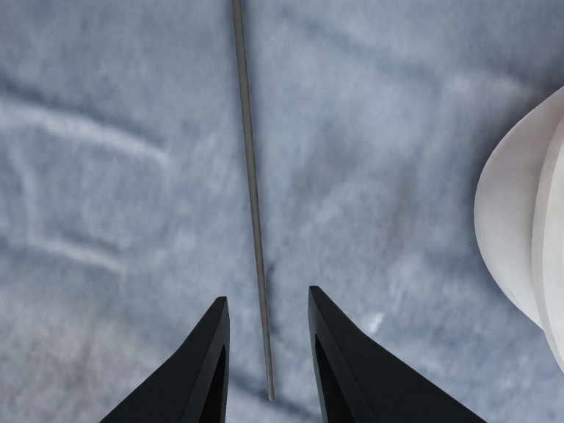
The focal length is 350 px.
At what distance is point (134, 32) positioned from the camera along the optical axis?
195mm

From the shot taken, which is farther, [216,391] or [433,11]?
[433,11]

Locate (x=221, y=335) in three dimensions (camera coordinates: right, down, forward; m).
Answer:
(-0.017, 0.035, 0.097)

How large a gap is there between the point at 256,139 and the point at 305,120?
1.21 inches

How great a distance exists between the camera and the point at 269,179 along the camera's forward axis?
8.14 inches

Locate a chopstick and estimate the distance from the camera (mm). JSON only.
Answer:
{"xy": [237, 35], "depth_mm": 192}

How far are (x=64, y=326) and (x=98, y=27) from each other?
6.80 inches

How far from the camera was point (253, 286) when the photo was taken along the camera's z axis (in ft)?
0.70

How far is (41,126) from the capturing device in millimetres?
196

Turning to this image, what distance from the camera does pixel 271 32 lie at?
19.9cm

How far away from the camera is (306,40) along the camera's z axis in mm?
201

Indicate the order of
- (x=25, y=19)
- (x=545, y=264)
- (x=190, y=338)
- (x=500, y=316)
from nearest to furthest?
(x=190, y=338) → (x=545, y=264) → (x=25, y=19) → (x=500, y=316)

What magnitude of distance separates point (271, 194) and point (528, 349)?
0.646 ft

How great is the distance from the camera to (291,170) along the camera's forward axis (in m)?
0.21

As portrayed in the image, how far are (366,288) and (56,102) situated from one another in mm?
212

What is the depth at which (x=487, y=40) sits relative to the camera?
0.21 m

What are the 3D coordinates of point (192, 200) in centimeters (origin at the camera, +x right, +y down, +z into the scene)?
(-5.3, -0.7, 20.5)

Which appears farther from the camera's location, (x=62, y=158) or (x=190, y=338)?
(x=62, y=158)
